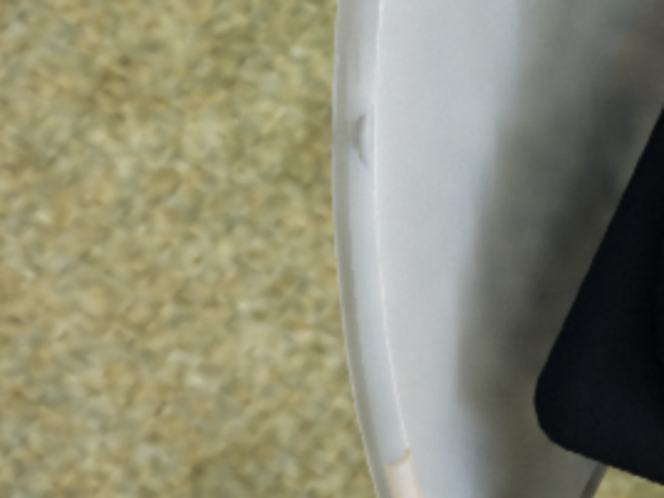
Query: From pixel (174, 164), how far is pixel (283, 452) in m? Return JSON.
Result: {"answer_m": 0.19}
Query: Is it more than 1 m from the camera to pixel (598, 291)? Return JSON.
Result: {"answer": true}
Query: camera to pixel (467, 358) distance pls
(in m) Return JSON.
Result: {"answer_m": 2.41}
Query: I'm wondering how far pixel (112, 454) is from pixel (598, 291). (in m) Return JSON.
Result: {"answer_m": 0.82}
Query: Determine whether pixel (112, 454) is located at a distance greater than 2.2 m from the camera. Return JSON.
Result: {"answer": true}
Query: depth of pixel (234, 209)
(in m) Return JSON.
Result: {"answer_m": 3.26}
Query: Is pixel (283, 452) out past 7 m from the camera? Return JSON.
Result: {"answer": false}
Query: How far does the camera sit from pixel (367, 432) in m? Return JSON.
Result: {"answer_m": 2.30}
